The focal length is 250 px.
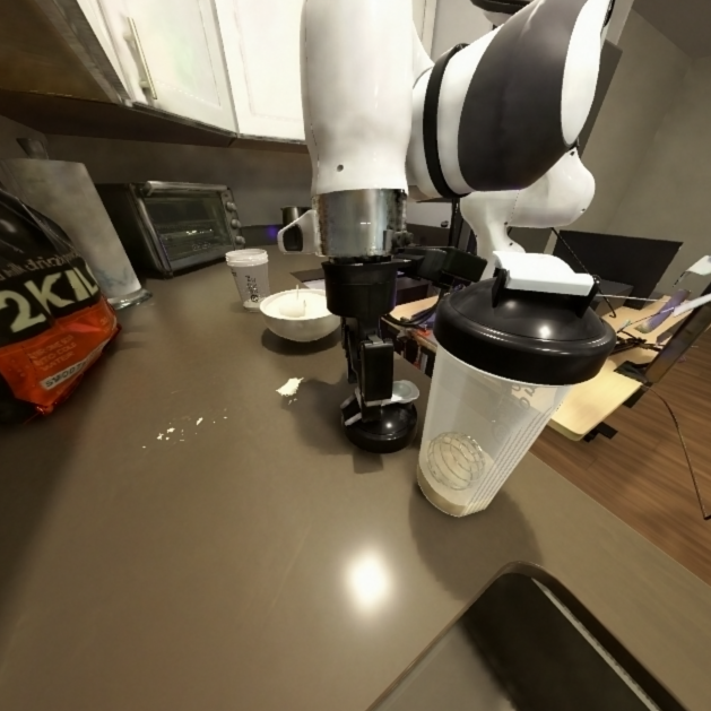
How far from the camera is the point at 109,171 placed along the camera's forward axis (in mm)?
1007

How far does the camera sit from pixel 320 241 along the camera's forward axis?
21.6 centimetres

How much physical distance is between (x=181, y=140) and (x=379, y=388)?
1400 mm

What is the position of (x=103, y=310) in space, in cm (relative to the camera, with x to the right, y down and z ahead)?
(-43.6, -7.8, 42.5)

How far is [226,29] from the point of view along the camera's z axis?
2.574ft

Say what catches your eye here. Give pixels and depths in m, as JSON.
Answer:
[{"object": "black shaker lid", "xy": [401, 415], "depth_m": 0.290}, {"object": "door", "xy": [86, 19], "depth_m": 0.318}, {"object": "clear blender bottle", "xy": [465, 457], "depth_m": 0.180}]

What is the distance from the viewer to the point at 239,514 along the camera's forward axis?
8.97 inches

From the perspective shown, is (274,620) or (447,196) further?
(447,196)

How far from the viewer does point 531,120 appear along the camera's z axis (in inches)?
6.15

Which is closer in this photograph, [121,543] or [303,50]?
[303,50]

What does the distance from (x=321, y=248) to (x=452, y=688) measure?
1.544 ft

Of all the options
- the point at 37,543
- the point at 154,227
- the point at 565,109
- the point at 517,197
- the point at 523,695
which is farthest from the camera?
the point at 154,227

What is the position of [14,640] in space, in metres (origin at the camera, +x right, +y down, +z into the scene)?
(-0.226, 0.189, 0.164)

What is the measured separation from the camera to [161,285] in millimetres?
792

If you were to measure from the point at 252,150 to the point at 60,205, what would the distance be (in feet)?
3.236

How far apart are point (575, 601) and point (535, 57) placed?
36.4 cm

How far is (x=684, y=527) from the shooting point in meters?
1.053

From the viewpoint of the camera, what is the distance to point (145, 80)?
61.7cm
